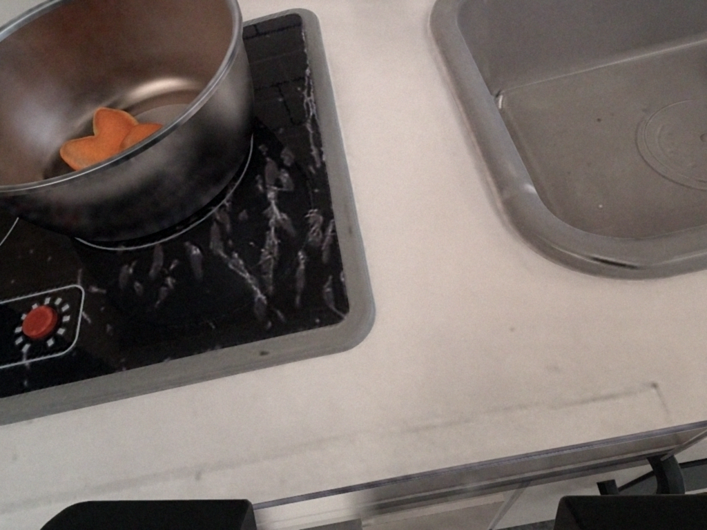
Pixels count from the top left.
the spot at (145, 125) observed depth - 0.191 metres
deeper object, the spot at (342, 112) vs the spot at (598, 70) - the spot at (598, 70)
camera-to-spot at (90, 117) distance - 0.233 metres
the spot at (270, 374) depth value - 0.157 metres
real distance the spot at (90, 117) to the spot at (158, 122) - 0.035 metres
sensor-to-spot at (410, 458) distance - 0.136 metres
range to the spot at (158, 122) - 0.227 metres
